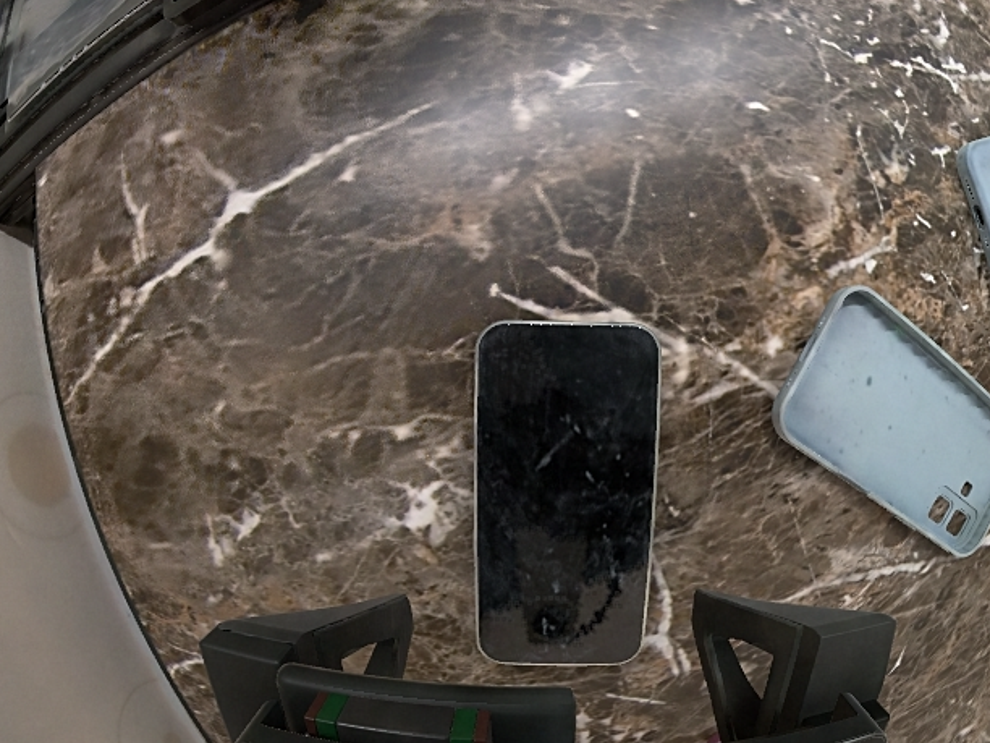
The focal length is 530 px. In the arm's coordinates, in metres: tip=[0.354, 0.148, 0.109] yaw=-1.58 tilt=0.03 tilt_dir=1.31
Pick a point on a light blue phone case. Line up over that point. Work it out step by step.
Light blue phone case: at (841, 402)
Where the gripper would land: (554, 563)
Gap right in the image ≈ 0.123 m
Gap up in the image ≈ 0.062 m
Image right, in the arm's axes = (cos(yaw), sin(yaw)) = (cos(-1.58), sin(-1.58)) = (-0.009, -1.000)
Image up, in the arm's axes = (-sin(yaw), cos(yaw)) = (1.000, -0.009)
Move = gap right × image right + gap up × image up = 0.123 × (-0.009, -1.000) + 0.062 × (1.000, -0.009) = (0.061, -0.124) m
New position = tip + move = (0.354, 0.148) + (0.061, -0.124) = (0.415, 0.024) m
Length of the move = √(0.061² + (-0.124)²) = 0.138 m
Lined up already (within 0.02 m)? 0.138 ≥ 0.02, so no
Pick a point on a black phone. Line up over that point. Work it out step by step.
Black phone: at (533, 428)
Where the gripper would land: (554, 563)
Gap right in the image ≈ -0.009 m
Gap up in the image ≈ 0.056 m
Image right, in the arm's axes = (cos(yaw), sin(yaw)) = (cos(-1.58), sin(-1.58)) = (-0.009, -1.000)
Image up, in the arm's axes = (-sin(yaw), cos(yaw)) = (1.000, -0.009)
Move = gap right × image right + gap up × image up = -0.009 × (-0.009, -1.000) + 0.056 × (1.000, -0.009) = (0.056, 0.008) m
New position = tip + move = (0.354, 0.148) + (0.056, 0.008) = (0.410, 0.156) m
Length of the move = √(0.056² + 0.008²) = 0.057 m
Lined up already (within 0.02 m)? 0.057 ≥ 0.02, so no
